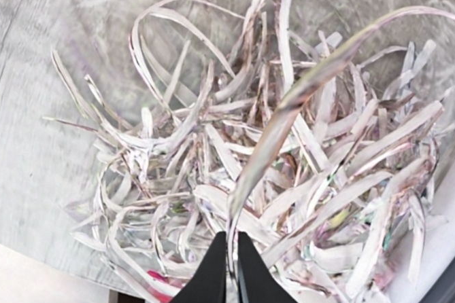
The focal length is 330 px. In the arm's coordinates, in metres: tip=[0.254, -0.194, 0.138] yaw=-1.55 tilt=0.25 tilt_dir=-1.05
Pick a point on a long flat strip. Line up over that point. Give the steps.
Long flat strip: pixel (352, 189)
Spot straight below the gripper: (191, 127)
Error right in the image ≈ 0.075 m
Error up in the image ≈ -0.009 m
Image right, in the arm's axes = (cos(yaw), sin(yaw)) = (cos(-1.55), sin(-1.55)) = (0.021, -1.000)
Image up, in the arm's axes = (-sin(yaw), cos(yaw)) = (1.000, 0.021)
Move = error right × image right + error up × image up = 0.075 × (0.021, -1.000) + (-0.009) × (1.000, 0.021) = (-0.007, -0.075) m
New position = tip + move = (0.254, -0.194) + (-0.007, -0.075) = (0.247, -0.269) m
Distance to move = √((-0.007)² + (-0.075)²) = 0.075 m
Lined up before moving (within 0.02 m)? 0.075 ≥ 0.02, so no
